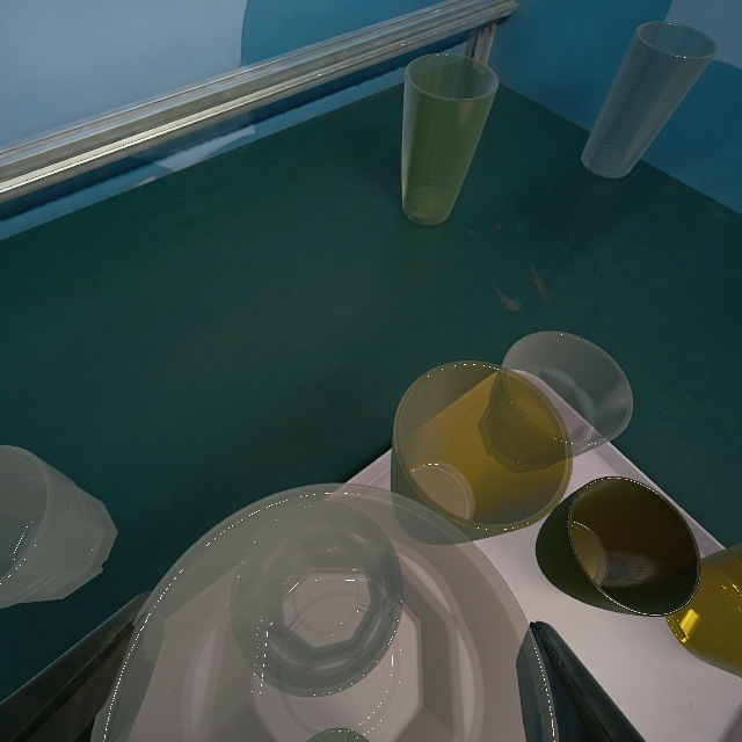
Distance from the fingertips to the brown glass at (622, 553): 266 mm.
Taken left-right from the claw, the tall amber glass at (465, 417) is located 59 mm to the right.
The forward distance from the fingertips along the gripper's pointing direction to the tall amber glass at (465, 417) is 165 mm.
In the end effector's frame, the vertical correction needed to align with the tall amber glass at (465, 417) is 34 mm down.
